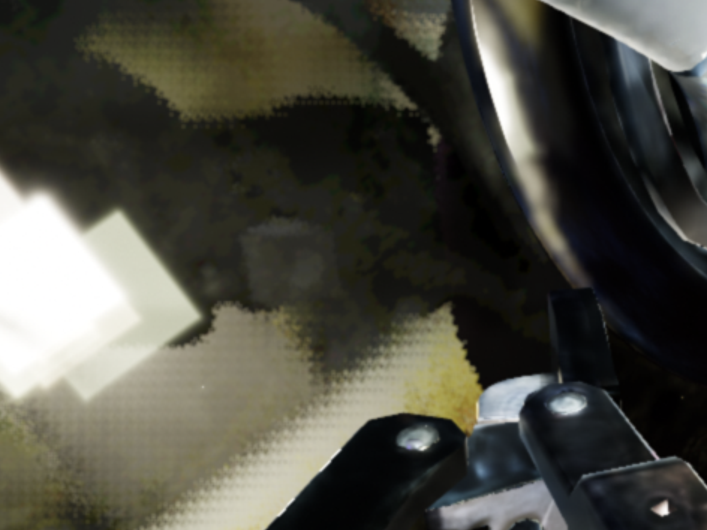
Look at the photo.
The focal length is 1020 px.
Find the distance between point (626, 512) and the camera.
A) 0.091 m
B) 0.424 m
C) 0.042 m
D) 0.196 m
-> A)
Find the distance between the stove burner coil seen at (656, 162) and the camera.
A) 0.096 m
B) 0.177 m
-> B)
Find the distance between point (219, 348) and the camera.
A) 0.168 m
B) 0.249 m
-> A)
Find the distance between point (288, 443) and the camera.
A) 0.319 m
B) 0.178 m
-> B)
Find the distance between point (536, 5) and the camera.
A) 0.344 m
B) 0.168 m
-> B)
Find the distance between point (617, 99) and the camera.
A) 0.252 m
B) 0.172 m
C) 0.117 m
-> B)
